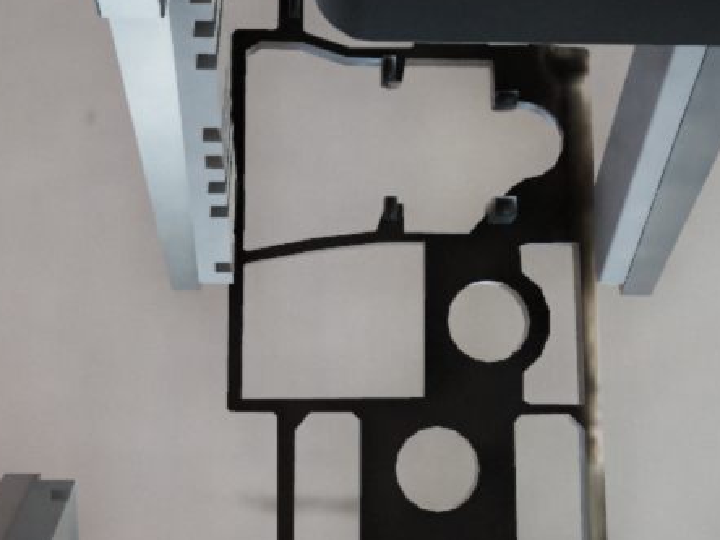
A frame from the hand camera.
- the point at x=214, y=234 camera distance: 5.2in.
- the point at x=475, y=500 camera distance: 5.4in.
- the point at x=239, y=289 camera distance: 5.5in.
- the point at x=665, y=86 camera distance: 4.5in.
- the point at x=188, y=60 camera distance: 4.4in.
